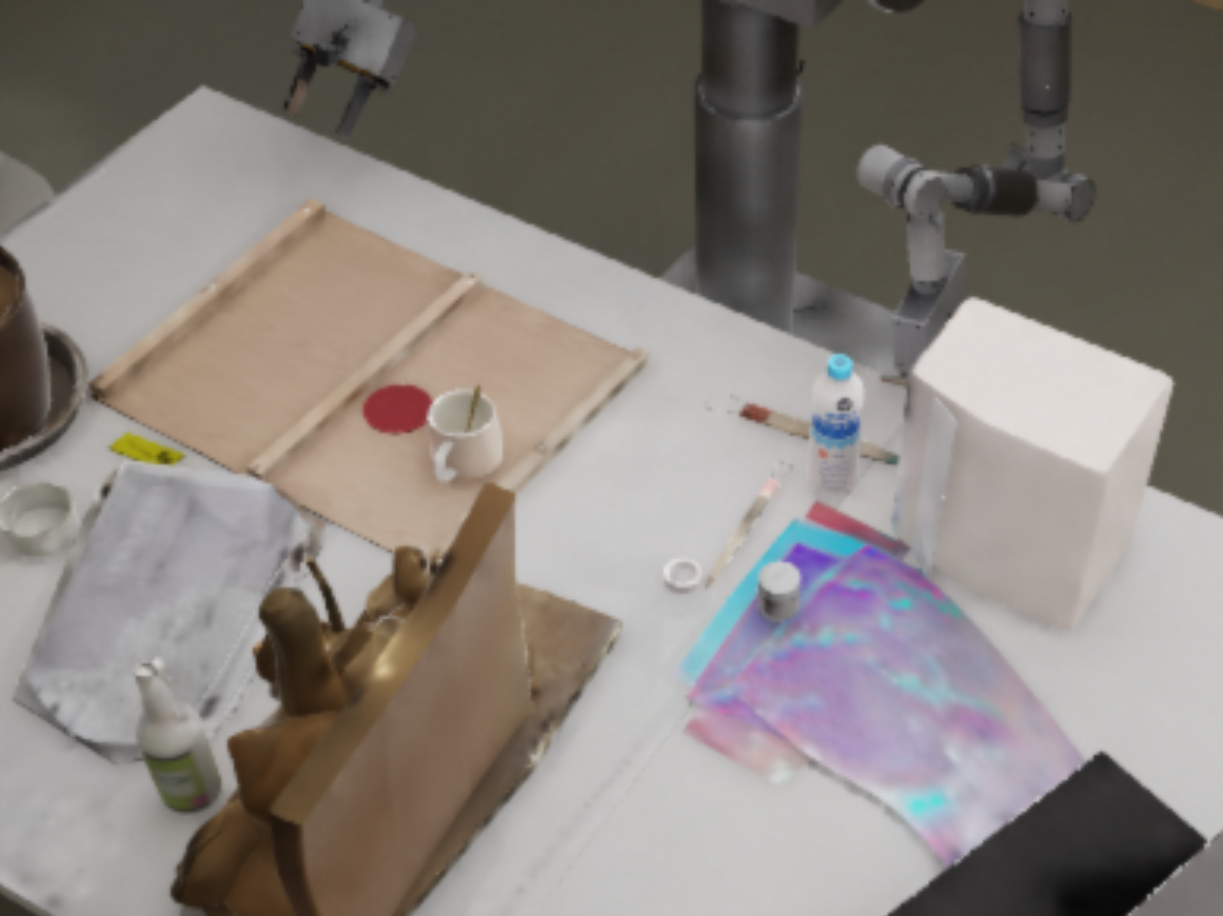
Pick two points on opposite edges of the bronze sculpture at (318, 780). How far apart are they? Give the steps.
Physical span: about 50.1 cm
Edges: (206, 915), (514, 545)
Apparent span = sqrt((514 - 206)^2 + (915 - 545)^2) = 481 px
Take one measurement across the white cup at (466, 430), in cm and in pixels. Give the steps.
Physical span: about 11.2 cm
Edges: (466, 391), (466, 479)
Apparent span = 479 - 391 = 88 px
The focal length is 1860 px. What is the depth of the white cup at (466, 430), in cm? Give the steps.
Distance = focal length * physical span / apparent span = 1860 * 11.2 / 88 = 236.7 cm
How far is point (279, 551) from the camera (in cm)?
221.7
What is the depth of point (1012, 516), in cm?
214.4
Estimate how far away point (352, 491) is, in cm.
230.2
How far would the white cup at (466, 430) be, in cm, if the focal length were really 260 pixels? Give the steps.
Distance = focal length * physical span / apparent span = 260 * 11.2 / 88 = 33.1 cm
